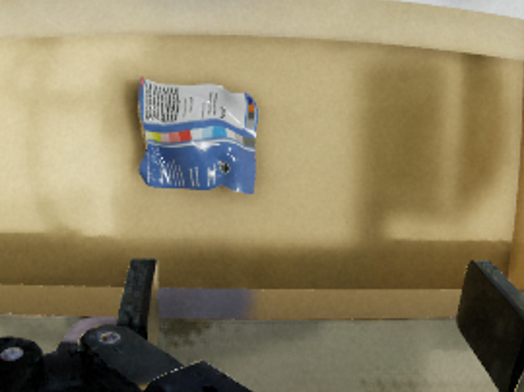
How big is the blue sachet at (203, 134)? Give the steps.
Actual size: about 7.0 cm
Endpoints: (141, 131), (254, 138)
Apparent size = sqrt((254 - 141)^2 + (138 - 131)^2) = 113 px
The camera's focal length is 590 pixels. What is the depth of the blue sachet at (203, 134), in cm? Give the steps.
Depth = focal length * actual size / apparent size = 590 * 7.0 / 113 = 36.5 cm
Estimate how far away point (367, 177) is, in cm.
36.8
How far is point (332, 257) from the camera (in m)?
0.380
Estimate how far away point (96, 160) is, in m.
0.365
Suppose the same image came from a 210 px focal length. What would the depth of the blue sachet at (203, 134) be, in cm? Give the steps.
Depth = focal length * actual size / apparent size = 210 * 7.0 / 113 = 13.0 cm
